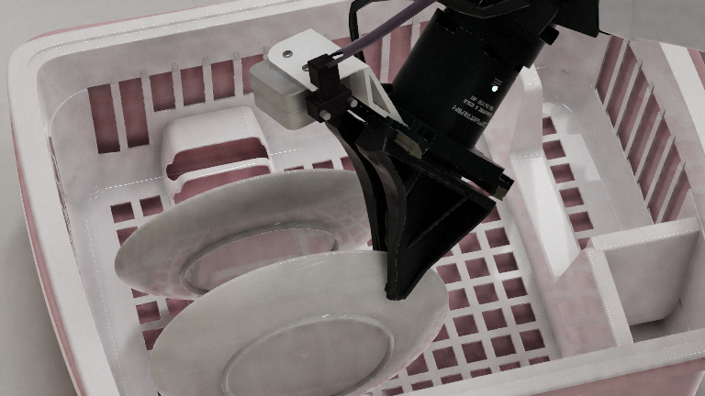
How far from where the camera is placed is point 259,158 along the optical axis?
1.503 m

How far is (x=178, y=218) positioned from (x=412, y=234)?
0.515ft

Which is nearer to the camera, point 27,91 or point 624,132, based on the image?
point 27,91

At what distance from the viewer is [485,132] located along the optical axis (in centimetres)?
157.0

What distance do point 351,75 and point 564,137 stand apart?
398mm

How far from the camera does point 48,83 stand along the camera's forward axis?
4.736ft

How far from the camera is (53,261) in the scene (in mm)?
1355

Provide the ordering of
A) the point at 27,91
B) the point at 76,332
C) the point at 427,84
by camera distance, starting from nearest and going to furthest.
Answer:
the point at 427,84 < the point at 76,332 < the point at 27,91

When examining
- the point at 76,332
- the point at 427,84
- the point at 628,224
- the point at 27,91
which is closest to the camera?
the point at 427,84

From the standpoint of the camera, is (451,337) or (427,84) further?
(451,337)

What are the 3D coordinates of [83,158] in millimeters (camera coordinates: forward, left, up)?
(1519, 177, 26)

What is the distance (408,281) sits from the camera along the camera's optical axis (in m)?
1.298

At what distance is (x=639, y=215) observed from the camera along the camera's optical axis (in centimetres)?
153.3

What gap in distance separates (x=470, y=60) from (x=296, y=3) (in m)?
0.260

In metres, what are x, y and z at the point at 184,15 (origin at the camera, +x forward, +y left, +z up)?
(1.454, 0.106, 0.116)

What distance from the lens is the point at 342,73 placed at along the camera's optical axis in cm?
119.1

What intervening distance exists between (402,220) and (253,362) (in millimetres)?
131

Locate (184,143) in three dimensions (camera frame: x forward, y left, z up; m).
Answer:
(1.507, 0.110, 0.036)

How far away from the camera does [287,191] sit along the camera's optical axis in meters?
1.359

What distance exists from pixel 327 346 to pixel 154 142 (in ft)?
0.877

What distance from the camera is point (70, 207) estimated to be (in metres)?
1.519

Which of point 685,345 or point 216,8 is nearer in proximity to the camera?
point 685,345

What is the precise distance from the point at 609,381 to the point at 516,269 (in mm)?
211
